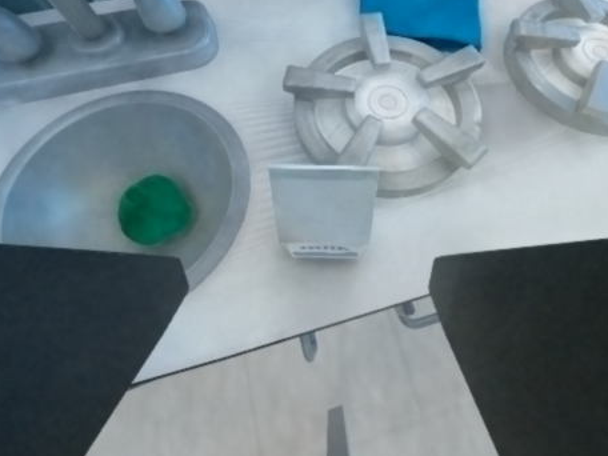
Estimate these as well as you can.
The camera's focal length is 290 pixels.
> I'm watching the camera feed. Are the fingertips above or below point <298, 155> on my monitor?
Below.
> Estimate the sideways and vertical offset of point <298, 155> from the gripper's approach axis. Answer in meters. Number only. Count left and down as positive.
(+0.017, +0.013)
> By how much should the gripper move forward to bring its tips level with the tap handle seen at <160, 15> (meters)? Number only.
0.173
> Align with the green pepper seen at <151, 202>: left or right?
left
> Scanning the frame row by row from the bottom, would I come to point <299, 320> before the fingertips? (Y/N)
Y.
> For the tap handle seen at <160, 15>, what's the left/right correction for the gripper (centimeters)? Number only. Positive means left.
+11.1
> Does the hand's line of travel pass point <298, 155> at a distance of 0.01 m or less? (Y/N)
N.
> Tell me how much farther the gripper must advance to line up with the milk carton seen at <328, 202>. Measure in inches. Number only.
1.4
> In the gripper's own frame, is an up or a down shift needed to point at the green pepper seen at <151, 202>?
down
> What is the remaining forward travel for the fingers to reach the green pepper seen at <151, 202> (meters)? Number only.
0.125
